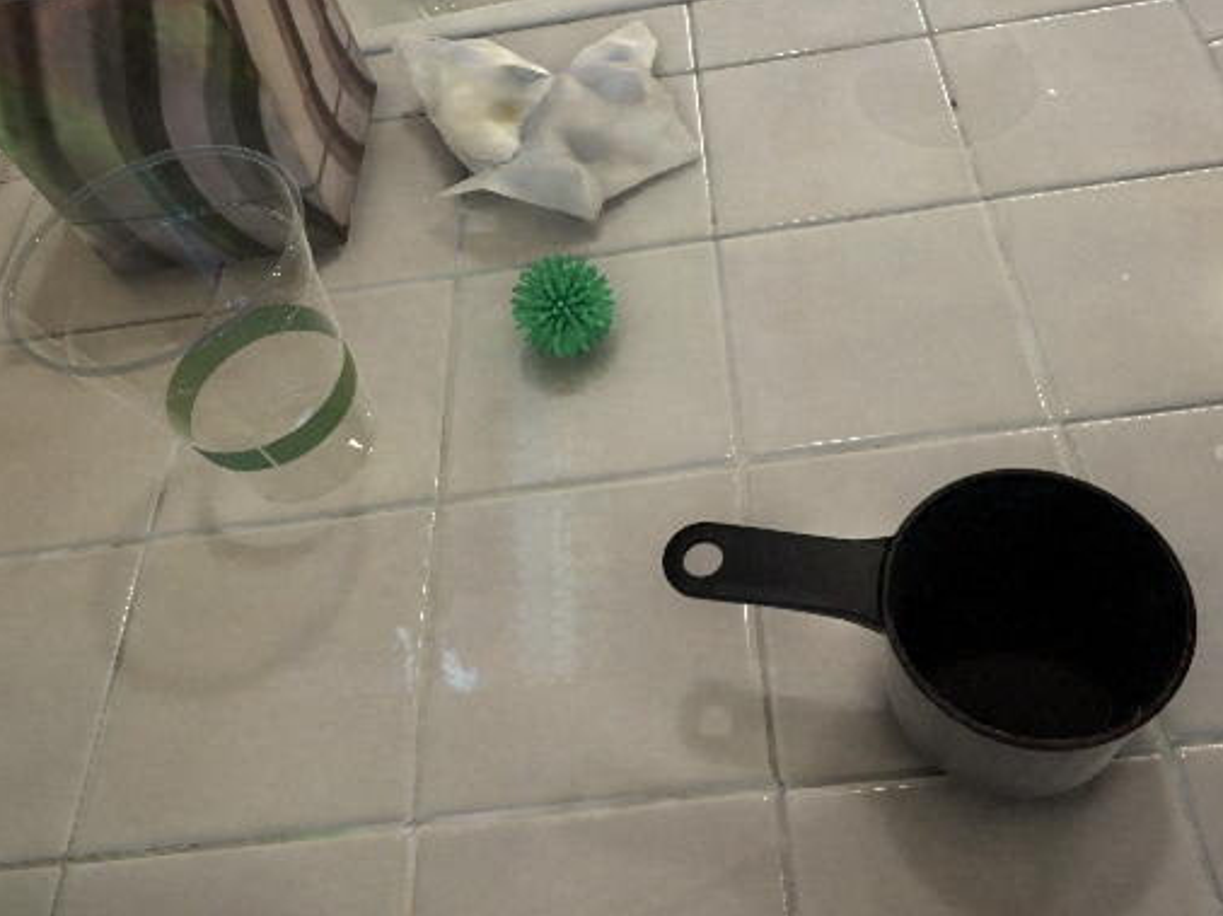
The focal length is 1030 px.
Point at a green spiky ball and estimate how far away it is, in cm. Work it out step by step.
Location: (569, 322)
Edges: (561, 254), (561, 357)
Span in the image = 357 - 254 = 103 px
True span ≈ 3.9 cm
Distance from the camera = focal length × true span / span in the image = 1030 × 3.9 / 103 = 39.0 cm
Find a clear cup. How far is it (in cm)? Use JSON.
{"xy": [206, 271], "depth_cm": 36.5}
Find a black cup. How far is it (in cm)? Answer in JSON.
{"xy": [1055, 574], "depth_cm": 31.4}
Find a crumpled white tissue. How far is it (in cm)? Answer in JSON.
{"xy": [636, 122], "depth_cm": 45.7}
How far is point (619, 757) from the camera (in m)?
0.313
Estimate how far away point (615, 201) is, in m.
0.450
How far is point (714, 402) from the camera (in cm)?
38.3
